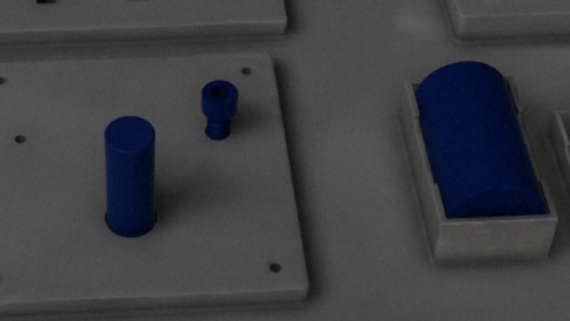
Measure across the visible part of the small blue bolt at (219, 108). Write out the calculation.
Physical size ≈ 2.2 cm
Opposite edges: (219, 79), (219, 140)
Size in pixels = 140 - 79 = 61 px
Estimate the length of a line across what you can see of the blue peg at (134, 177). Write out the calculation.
Physical size ≈ 1.5 cm
Opposite edges: (106, 177), (154, 177)
Size in pixels = 154 - 106 = 48 px
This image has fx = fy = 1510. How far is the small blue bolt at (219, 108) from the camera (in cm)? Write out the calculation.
Depth = focal length * physical size / size in pixels = 1510 * 2.2 / 61 = 54.5 cm
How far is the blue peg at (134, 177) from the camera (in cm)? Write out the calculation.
Depth = focal length * physical size / size in pixels = 1510 * 1.5 / 48 = 47.2 cm
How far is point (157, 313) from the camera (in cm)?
48.5
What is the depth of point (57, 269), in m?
0.488
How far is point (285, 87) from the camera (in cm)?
56.0
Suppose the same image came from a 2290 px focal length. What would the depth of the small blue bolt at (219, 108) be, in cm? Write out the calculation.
Depth = focal length * physical size / size in pixels = 2290 * 2.2 / 61 = 82.6 cm
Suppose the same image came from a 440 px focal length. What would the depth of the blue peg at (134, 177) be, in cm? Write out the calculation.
Depth = focal length * physical size / size in pixels = 440 * 1.5 / 48 = 13.8 cm
